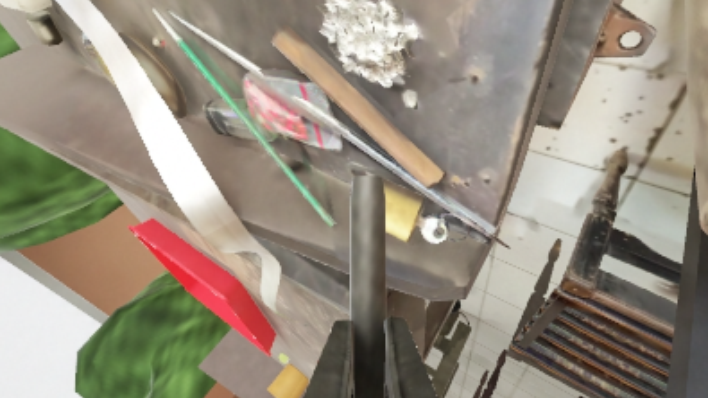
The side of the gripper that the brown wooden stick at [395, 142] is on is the right.
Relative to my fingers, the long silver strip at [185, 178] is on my left.
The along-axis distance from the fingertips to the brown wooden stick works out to 9 cm.
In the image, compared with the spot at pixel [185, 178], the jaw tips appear lower.
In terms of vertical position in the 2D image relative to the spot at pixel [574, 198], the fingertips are further down.
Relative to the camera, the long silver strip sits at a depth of 21 cm.
